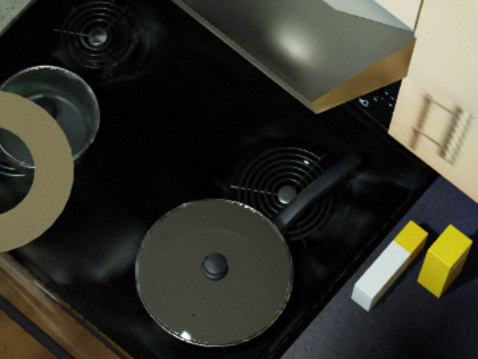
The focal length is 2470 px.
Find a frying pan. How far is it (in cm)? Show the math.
Location: (325, 180)
Edges: (276, 226), (357, 153)
Size in pixels = sqrt((357 - 276)**2 + (226 - 153)**2) = 109 px
Physical size ~ 19.5 cm
Depth = focal length * physical size / size in pixels = 2470 * 19.5 / 109 = 441.9 cm
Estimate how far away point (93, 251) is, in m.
4.366
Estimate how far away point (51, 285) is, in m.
4.334
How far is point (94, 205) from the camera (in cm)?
440.0
